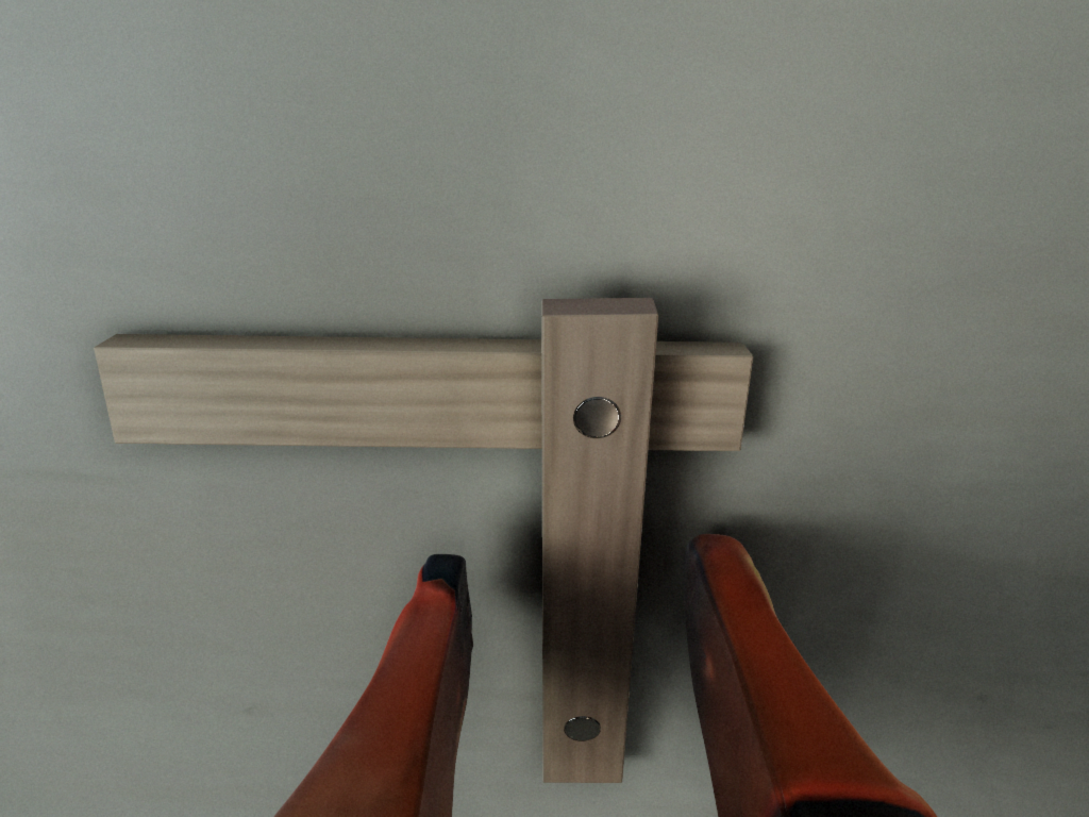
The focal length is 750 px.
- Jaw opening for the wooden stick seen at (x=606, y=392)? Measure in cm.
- 1.7cm.
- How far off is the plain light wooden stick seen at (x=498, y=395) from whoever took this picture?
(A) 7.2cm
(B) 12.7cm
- B
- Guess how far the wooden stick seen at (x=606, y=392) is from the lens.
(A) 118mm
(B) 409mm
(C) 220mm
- A
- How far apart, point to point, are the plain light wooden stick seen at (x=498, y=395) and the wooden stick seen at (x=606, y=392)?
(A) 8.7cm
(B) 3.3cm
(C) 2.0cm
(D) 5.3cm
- C
